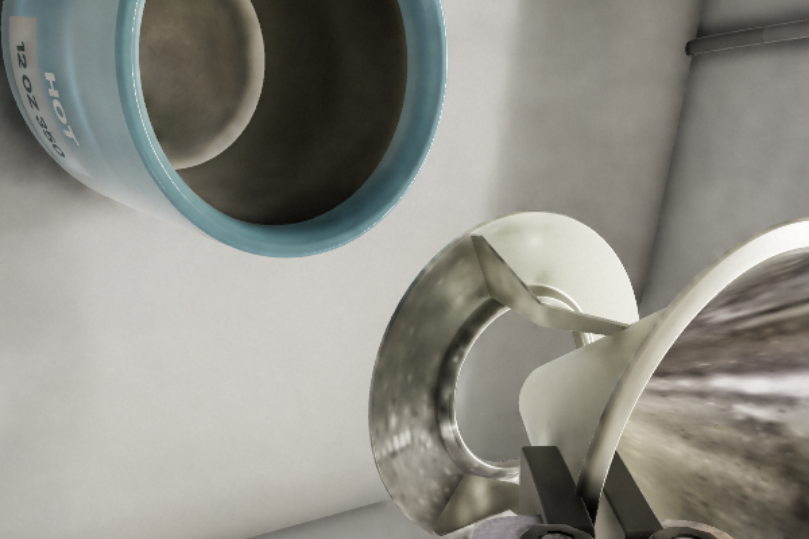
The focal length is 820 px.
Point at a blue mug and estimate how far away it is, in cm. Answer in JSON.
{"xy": [283, 125], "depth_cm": 23.9}
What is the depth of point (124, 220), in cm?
25.0
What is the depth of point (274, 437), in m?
0.311
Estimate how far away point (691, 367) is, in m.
0.212
